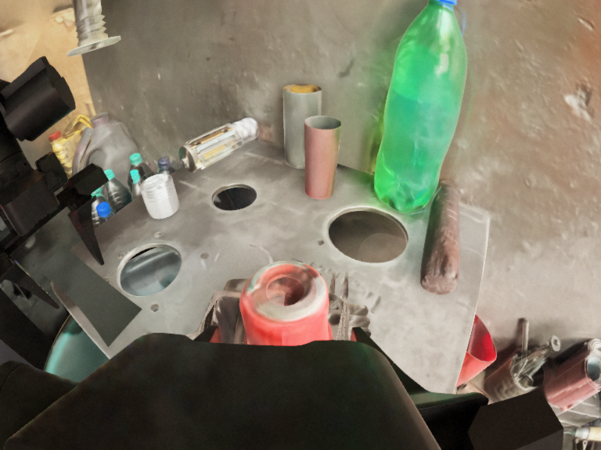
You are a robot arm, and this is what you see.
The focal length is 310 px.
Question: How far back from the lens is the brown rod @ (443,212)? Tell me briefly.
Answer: Roughly 328 millimeters.

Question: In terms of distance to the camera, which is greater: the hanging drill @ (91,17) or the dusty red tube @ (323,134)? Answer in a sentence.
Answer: I'd go with the dusty red tube.

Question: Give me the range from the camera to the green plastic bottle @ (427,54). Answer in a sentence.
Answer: It's roughly 245 millimeters from the lens.

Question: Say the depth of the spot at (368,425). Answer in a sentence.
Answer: Its depth is about 23 millimeters.

